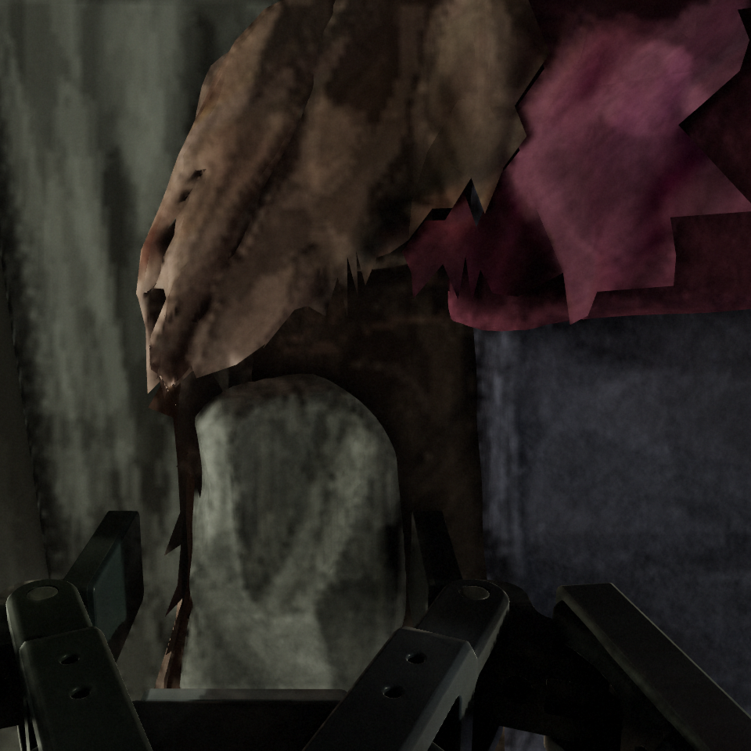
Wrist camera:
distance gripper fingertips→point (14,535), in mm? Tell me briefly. Straight-line range from the fingertips to point (14,535): 77 mm.
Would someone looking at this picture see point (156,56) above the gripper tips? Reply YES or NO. YES.
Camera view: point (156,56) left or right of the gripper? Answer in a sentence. To bring the tool in line with point (156,56), nudge it left.
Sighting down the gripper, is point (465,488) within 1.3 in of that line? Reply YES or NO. NO
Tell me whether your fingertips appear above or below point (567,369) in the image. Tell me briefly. The fingertips appear below point (567,369) in the image.
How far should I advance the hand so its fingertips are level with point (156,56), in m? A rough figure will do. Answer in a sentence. Point (156,56) lies ahead of the gripper tips, along the gripper axis, by 0.05 m.
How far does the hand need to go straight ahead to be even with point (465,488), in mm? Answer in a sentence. The forward offset of point (465,488) from the gripper's fingertips along the tool axis is 16 mm.
